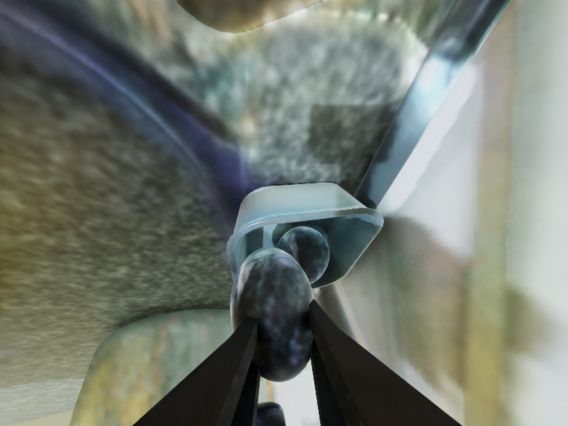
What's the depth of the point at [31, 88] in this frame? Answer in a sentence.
The depth is 8.0 centimetres.
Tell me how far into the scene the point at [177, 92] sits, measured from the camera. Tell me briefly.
Depth: 9.1 centimetres.
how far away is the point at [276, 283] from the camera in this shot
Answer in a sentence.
It's roughly 9.0 centimetres from the lens.
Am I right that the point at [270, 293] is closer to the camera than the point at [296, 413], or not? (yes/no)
Yes
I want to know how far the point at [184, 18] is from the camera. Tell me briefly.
Depth: 7.5 centimetres.
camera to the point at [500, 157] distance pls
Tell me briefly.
Around 8.6 centimetres.
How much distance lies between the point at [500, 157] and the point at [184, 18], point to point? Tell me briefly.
Straight line: 13.9 centimetres.
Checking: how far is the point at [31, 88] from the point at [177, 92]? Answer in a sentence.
That's roughly 5.4 centimetres.
